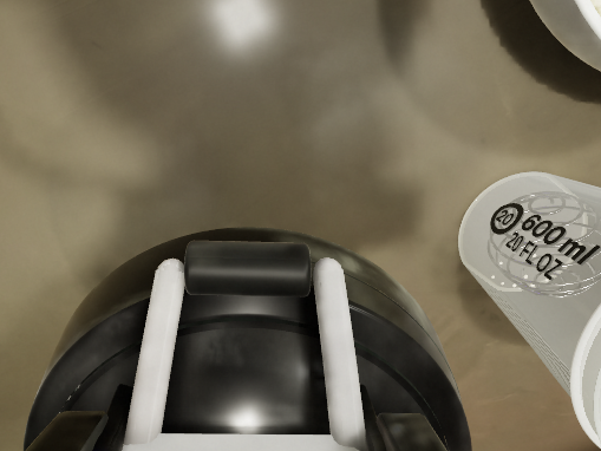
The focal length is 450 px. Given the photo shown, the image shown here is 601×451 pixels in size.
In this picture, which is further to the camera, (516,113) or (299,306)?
(516,113)

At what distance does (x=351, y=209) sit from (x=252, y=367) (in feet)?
0.596

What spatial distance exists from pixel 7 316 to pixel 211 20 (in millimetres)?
204

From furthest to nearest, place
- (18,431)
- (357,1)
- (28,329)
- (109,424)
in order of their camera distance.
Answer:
(18,431) → (28,329) → (357,1) → (109,424)

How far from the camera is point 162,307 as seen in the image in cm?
7.3

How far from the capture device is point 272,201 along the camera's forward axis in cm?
24.6

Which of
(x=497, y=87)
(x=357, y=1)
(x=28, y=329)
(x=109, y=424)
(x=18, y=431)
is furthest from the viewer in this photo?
(x=18, y=431)

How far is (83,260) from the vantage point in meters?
0.248

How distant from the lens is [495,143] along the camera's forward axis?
0.247 meters

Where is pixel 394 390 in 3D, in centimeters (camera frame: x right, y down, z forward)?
(1.7, 2.9, 8.4)

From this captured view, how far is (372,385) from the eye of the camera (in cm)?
8.2

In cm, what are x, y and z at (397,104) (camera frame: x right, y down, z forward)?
(4.9, -6.2, 23.4)

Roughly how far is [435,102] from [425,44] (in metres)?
0.029

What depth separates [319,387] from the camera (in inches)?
3.09

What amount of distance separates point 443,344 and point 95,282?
0.210 meters

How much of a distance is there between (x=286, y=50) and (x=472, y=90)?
3.83 inches

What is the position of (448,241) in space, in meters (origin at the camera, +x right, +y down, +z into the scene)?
(0.082, 0.008, 0.264)

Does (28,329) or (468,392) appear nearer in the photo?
(28,329)

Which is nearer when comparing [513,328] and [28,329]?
[28,329]

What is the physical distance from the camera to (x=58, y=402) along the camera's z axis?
83mm

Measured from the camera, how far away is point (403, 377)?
85 mm

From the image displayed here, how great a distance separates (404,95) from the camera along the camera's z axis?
9.18 inches

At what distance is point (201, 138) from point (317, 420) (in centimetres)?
18.0
